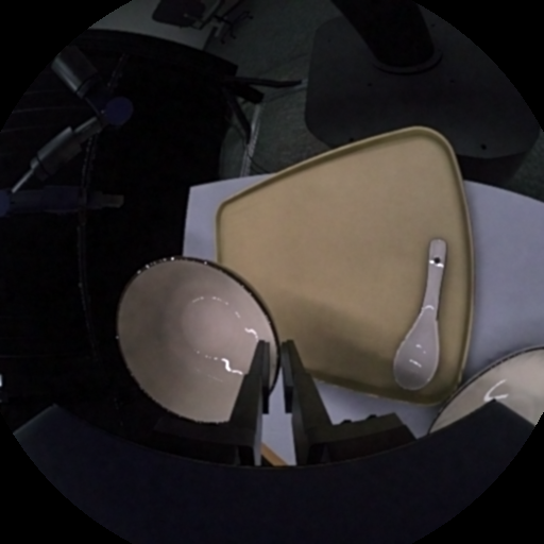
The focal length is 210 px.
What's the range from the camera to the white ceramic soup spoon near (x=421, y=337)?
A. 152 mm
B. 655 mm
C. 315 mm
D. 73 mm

A

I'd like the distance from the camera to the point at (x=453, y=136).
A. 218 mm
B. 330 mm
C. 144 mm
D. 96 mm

A

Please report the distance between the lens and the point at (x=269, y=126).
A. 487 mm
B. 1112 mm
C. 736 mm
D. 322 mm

B

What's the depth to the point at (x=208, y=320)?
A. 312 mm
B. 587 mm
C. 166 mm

C

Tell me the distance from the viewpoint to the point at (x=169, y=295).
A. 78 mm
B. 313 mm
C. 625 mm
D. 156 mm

D

